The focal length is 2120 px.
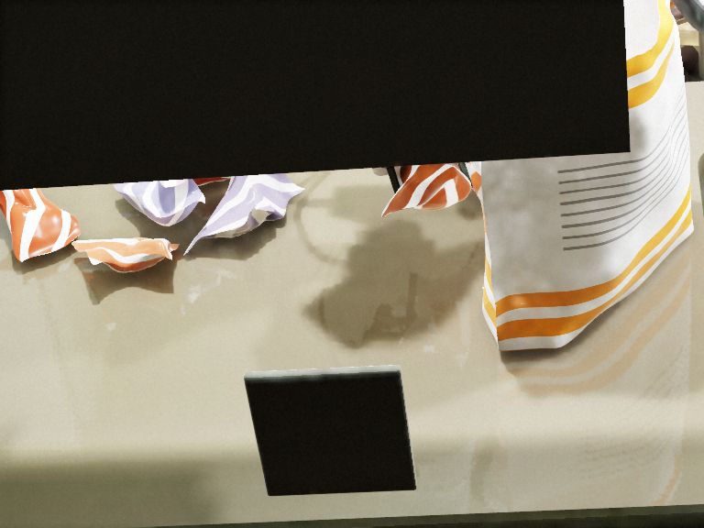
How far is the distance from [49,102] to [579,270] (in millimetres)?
589

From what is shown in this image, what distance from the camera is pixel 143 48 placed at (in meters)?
1.197

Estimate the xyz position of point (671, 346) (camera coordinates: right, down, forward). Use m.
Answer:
(0.259, 0.067, 1.717)

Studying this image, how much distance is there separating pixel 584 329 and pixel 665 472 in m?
0.173

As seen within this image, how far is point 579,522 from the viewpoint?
1.451 meters

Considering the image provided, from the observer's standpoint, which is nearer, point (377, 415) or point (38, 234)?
point (377, 415)

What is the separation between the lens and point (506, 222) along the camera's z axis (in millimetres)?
1658

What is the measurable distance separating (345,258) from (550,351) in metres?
0.218

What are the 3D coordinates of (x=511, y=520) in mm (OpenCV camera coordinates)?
(110, 177, 1463)

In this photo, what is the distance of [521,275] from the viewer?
1685 millimetres

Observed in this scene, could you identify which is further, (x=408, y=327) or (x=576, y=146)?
(x=408, y=327)

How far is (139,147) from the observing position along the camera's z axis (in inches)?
48.98

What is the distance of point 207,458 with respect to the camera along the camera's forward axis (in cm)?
168.2

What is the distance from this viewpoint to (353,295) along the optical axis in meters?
1.808

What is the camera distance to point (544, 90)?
1202mm

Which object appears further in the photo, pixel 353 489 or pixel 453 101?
pixel 353 489

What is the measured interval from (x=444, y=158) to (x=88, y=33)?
8.58 inches
